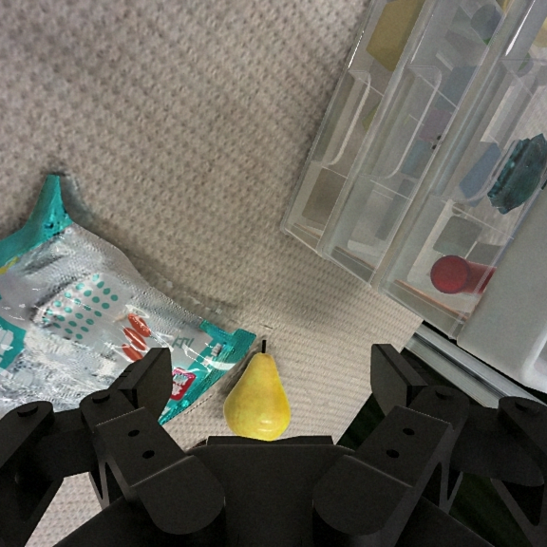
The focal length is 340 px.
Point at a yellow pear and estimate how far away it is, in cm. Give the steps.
Location: (268, 420)
Edges: (239, 380), (290, 411)
Size in the image = √((290 − 239)² + (411 − 380)²) = 60 px
True size ≈ 6.4 cm
Distance = focal length × true size / size in the image = 340 × 6.4 / 60 = 36.3 cm
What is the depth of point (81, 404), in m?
0.099
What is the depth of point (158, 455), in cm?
7.0
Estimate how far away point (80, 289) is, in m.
0.223
